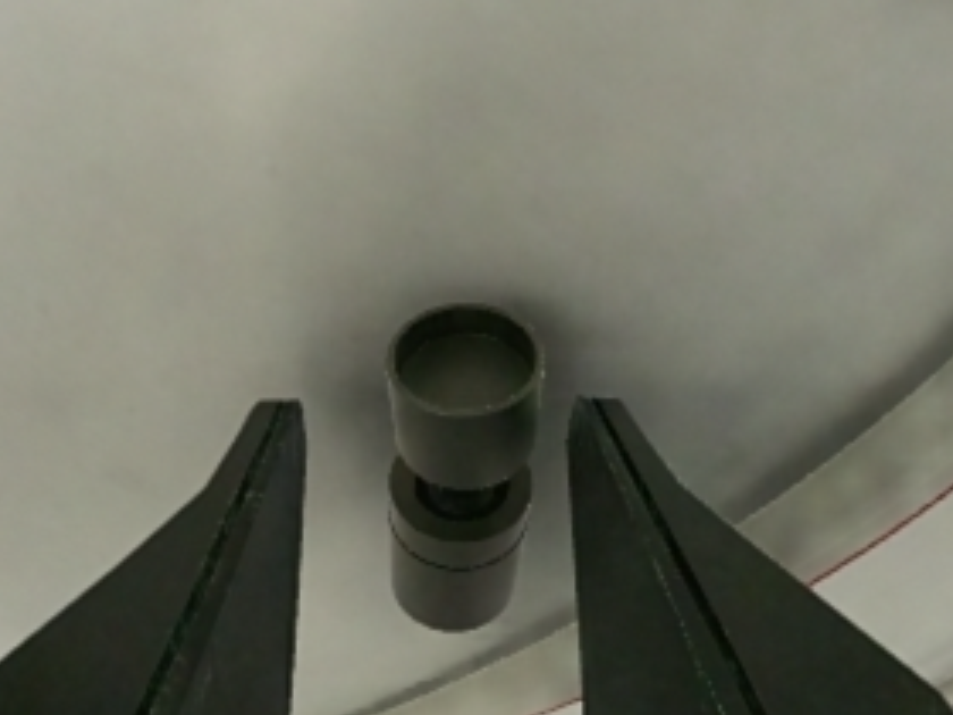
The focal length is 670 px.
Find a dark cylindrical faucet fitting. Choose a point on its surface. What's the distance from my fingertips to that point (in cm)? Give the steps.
Where the fingertips would meet: pixel (437, 472), depth ≈ 11.5 cm
Dark cylindrical faucet fitting: pixel (457, 512), depth ≈ 11.5 cm
Ahead = object depth - fingertip depth = 11.5 - 11.5 = 0.0 cm
Right of the fingertips ≈ 0.4 cm
Down from the fingertips ≈ 0.8 cm
Distance = sqrt(ahead^2 + right^2 + down^2) = sqrt(0.0^2 + 0.4^2 + 0.8^2) = 0.9 cm
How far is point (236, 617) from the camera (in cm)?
6.9
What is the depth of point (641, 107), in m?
0.087
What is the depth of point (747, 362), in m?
0.117
